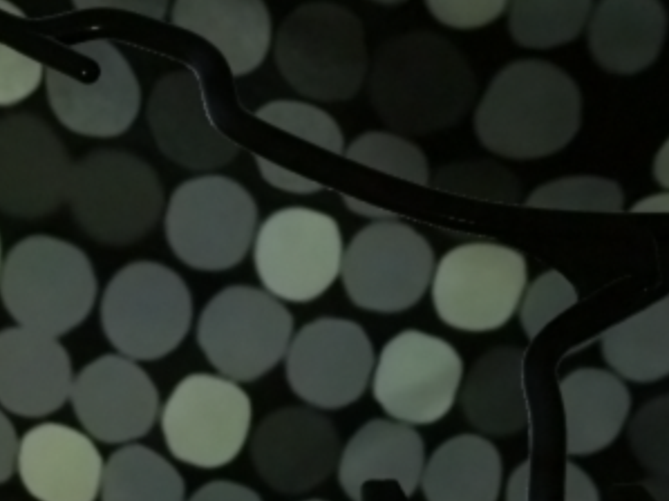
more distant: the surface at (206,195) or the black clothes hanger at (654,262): The surface at (206,195).
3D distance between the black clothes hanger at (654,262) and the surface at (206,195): 146 mm.
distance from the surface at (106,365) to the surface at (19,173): 64 mm.
